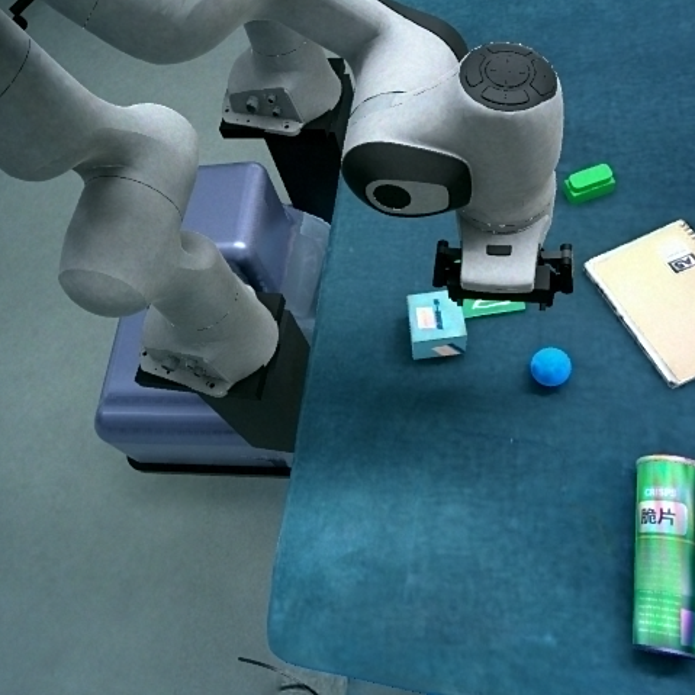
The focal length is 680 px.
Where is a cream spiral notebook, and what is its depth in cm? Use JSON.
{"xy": [672, 279], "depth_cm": 92.9}
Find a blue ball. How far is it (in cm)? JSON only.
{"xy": [552, 364], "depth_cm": 87.6}
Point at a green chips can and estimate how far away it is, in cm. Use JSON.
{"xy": [658, 597], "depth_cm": 72.4}
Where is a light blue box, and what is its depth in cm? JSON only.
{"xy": [447, 319], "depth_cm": 92.4}
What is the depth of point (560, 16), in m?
1.197
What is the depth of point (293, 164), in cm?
131.2
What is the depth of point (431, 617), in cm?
82.5
